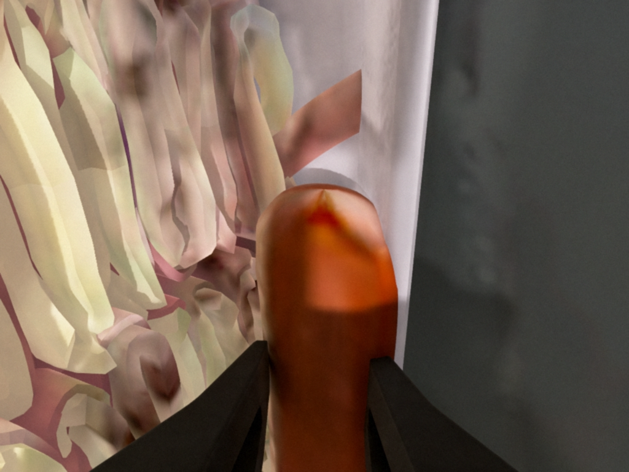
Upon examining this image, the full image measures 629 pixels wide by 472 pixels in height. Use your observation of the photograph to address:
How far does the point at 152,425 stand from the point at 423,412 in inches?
1.83

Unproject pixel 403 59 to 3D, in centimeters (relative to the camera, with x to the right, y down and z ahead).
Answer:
(1.4, -2.7, 7.5)

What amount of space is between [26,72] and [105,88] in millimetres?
13

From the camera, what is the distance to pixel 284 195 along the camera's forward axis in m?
0.099

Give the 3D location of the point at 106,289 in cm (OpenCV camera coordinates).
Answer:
(-3.7, 1.0, 8.8)

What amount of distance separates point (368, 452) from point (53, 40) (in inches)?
3.70

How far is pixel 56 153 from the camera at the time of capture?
68 millimetres

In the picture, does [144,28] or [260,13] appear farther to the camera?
[260,13]

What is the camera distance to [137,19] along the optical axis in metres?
0.073

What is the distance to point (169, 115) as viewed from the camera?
0.089 metres

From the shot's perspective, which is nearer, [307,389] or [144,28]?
[144,28]

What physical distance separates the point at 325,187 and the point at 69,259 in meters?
0.048

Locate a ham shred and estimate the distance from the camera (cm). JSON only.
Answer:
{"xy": [300, 134], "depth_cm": 11.1}

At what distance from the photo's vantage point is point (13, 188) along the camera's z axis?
2.70 inches

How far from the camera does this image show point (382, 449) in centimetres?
9.9

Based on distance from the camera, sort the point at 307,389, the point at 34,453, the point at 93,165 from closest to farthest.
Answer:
1. the point at 34,453
2. the point at 93,165
3. the point at 307,389

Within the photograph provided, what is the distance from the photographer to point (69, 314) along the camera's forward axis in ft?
0.262

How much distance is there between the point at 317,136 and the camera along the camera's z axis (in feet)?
0.358
